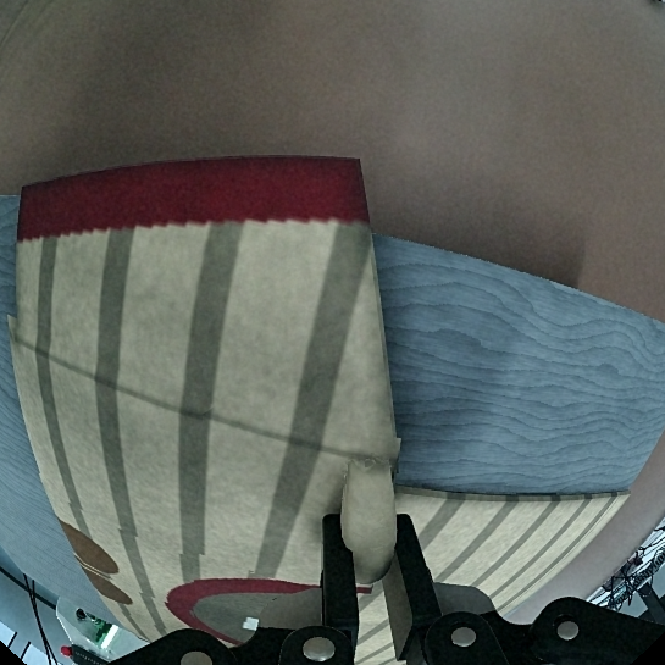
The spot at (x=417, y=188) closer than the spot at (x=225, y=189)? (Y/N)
N
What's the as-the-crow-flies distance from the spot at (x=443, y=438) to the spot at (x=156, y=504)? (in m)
Approximately 0.090 metres
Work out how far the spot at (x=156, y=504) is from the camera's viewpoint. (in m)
Approximately 0.081 metres
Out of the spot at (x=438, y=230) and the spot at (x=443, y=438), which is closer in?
The spot at (x=443, y=438)
